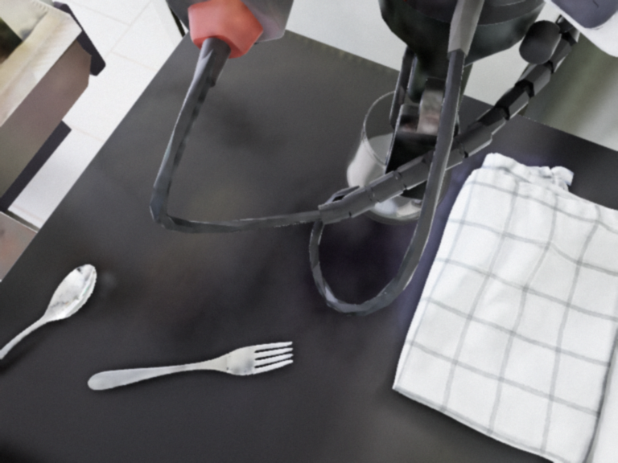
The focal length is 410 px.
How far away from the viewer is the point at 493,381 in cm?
32.2

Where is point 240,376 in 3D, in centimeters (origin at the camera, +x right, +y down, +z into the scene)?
(-5.9, 12.4, 34.8)

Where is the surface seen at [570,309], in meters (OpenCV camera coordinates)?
(0.216, 0.065, 0.336)

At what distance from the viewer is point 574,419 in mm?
300

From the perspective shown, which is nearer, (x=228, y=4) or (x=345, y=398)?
(x=228, y=4)

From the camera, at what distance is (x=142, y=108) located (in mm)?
443

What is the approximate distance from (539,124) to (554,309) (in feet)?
0.625

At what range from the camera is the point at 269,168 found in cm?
41.1

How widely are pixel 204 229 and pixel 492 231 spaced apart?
0.268 metres

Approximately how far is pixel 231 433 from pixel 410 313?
0.181 metres

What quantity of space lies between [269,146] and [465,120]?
0.203m

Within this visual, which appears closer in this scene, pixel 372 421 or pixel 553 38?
pixel 553 38

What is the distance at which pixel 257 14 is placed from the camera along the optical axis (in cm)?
13.2

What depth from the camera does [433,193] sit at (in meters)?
0.127

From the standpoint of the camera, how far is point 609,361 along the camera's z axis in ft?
1.029

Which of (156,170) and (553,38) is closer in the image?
(553,38)

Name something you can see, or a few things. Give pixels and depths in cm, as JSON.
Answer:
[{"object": "spoon", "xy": [75, 295], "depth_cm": 37.7}, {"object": "white checked towel", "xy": [524, 391], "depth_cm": 31.5}, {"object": "fork", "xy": [241, 363], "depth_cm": 34.9}]

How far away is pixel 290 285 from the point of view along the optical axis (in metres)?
0.371
